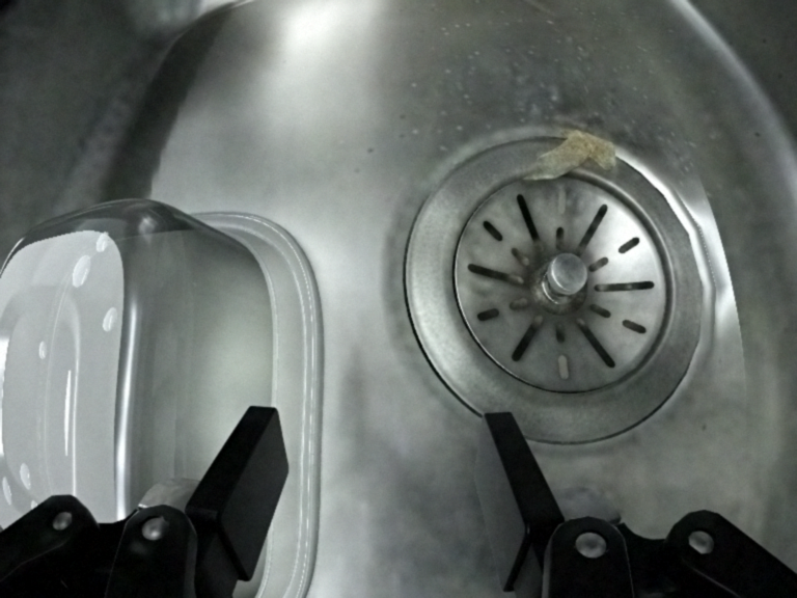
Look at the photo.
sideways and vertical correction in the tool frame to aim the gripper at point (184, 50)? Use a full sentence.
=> In the tool frame, pointing the fingers straight at point (184, 50) calls for a shift of 15.7cm to the left and 19.1cm up.
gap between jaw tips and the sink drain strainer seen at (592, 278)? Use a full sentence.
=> The distance separating the sink drain strainer seen at (592, 278) from the fingertips is 10.1cm.
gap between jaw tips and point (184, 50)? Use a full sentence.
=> The distance separating point (184, 50) from the fingertips is 29.1cm.
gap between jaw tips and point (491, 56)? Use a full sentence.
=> The distance separating point (491, 56) from the fingertips is 16.6cm.
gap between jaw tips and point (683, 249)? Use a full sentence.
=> The distance separating point (683, 249) from the fingertips is 12.9cm.
